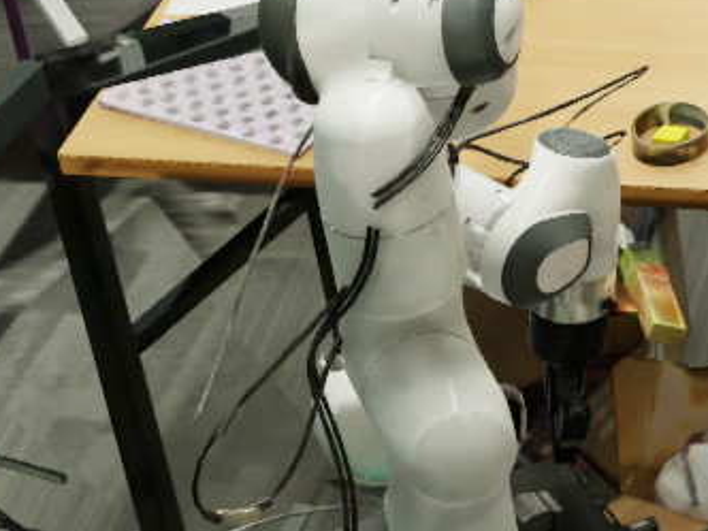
What distance separates the dark ring at [657, 114] from the camera (feet)?
The camera is 11.4 feet from the dark ring at [657, 114].
From the camera, how far is the point at [549, 485] (feet)?
10.6 feet from the camera.
Answer this for the image: the point at [271, 171] closer to the camera than the point at [632, 391]?
Yes
